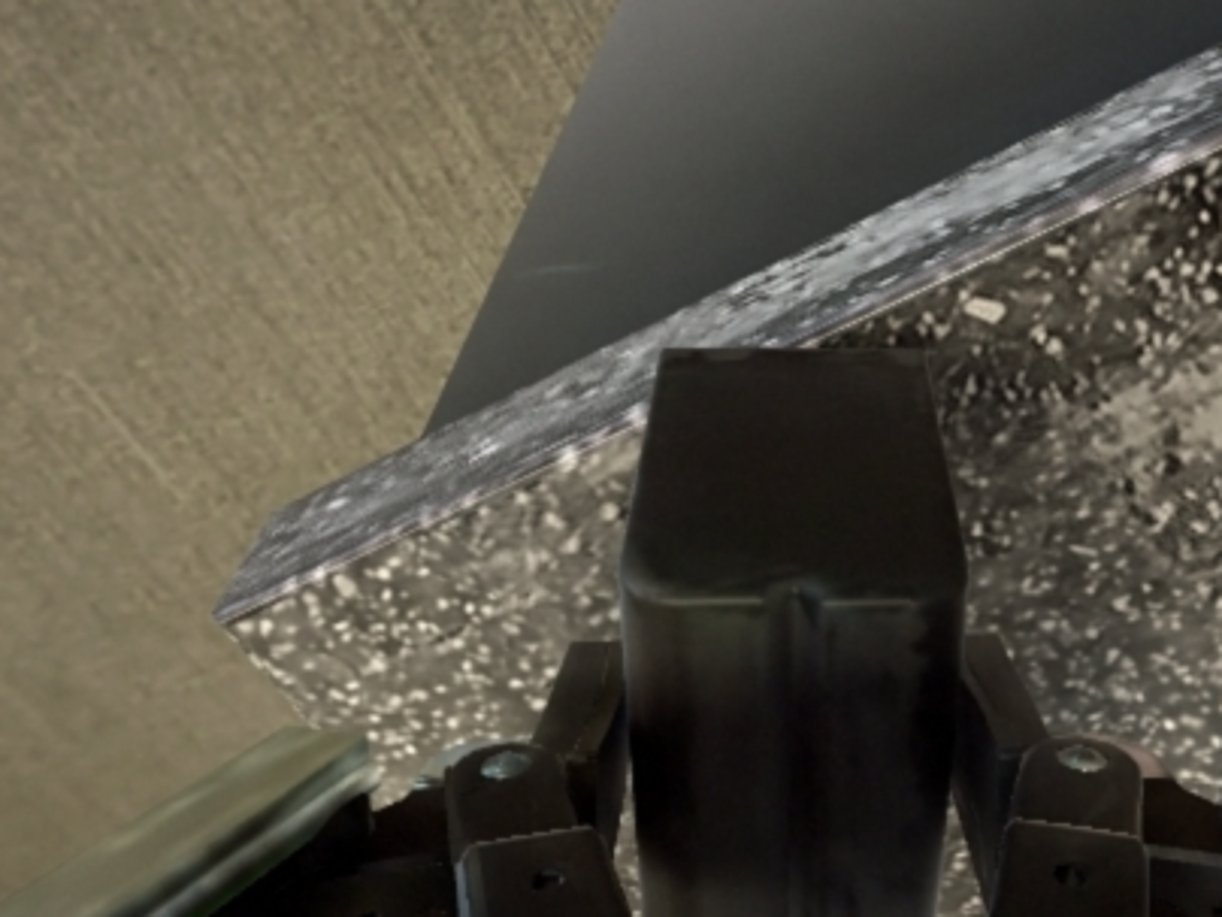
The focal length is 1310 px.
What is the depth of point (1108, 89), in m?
0.263
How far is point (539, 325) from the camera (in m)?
0.322
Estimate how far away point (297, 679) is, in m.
0.233
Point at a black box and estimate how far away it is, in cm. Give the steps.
Position in the image: (736, 540)
Edges: (623, 655), (961, 655)
Size in pixels = 961 - 623 = 338 px
Physical size ≈ 3.7 cm
Depth = focal length × physical size / size in pixels = 1310 × 3.7 / 338 = 14.3 cm
